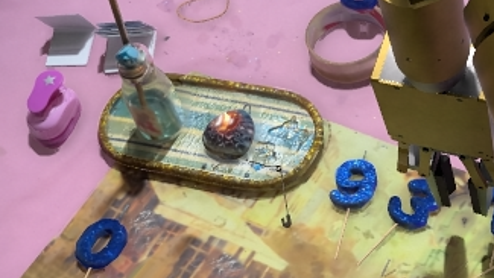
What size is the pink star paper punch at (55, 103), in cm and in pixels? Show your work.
Actual size ≈ 7.3 cm
Opposite edges: (39, 144), (65, 78)
Size in the image = √((65 - 39)² + (144 - 78)²) = 71 px
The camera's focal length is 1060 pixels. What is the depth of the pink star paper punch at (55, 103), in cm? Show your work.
Distance = focal length × actual size / size in the image = 1060 × 7.3 / 71 = 109.0 cm
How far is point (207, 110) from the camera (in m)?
1.08
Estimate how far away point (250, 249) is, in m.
1.00
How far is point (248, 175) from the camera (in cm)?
103.1
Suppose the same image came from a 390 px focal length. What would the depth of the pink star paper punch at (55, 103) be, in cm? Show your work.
Distance = focal length × actual size / size in the image = 390 × 7.3 / 71 = 40.1 cm
